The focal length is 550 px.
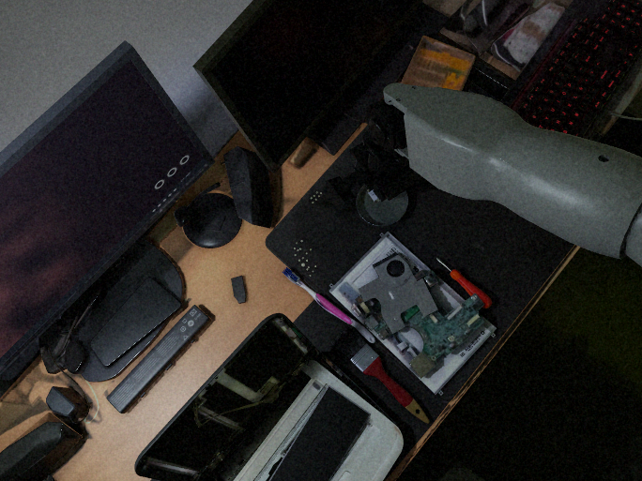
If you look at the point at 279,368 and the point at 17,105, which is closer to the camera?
the point at 279,368

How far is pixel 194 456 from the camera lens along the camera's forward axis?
2.537 ft

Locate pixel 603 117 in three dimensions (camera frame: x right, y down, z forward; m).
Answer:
(0.499, -0.217, 0.957)

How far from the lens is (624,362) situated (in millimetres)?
1513

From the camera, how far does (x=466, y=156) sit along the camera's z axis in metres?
0.602

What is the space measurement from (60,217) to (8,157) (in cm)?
12.8

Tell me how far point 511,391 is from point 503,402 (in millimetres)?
38

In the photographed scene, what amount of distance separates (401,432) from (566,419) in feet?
2.818

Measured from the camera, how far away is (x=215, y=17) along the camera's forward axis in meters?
1.167

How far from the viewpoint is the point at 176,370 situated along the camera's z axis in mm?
904

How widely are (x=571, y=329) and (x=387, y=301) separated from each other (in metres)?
0.916

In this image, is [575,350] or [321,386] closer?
[321,386]

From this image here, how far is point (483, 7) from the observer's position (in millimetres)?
1016

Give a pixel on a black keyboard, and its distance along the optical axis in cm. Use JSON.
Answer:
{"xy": [588, 68], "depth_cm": 95.3}

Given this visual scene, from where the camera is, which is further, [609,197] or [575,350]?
[575,350]

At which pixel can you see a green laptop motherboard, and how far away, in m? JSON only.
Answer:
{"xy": [440, 327], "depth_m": 0.864}

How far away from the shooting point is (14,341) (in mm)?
822

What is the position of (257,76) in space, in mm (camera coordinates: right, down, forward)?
(-90, -233, 773)

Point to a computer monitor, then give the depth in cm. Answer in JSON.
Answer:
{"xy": [86, 172], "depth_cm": 73.3}

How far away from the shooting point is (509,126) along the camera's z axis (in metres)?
0.601
